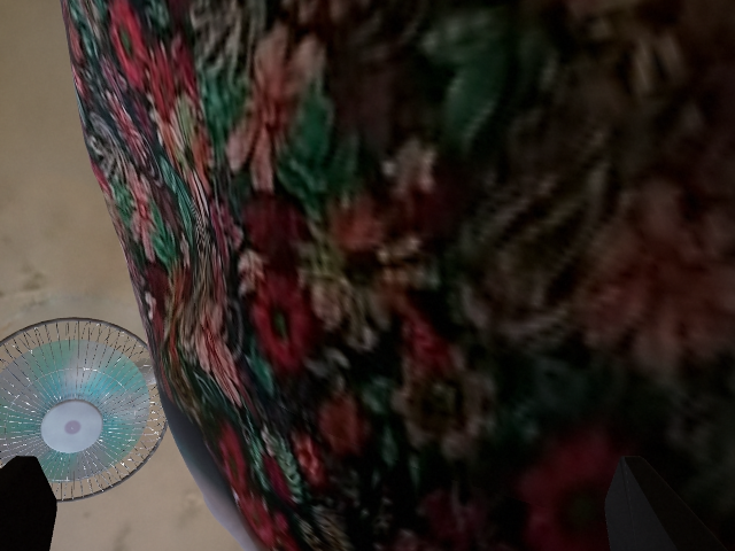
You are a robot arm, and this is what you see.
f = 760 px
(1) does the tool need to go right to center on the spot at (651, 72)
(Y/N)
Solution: Y
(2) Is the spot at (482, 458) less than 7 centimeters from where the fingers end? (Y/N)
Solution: Y
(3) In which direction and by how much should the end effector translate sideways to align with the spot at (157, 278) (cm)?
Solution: 6.7 left
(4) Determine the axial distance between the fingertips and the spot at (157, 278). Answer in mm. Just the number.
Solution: 129
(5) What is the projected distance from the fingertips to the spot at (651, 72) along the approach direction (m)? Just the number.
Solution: 0.062
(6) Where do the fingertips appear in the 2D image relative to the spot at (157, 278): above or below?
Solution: below
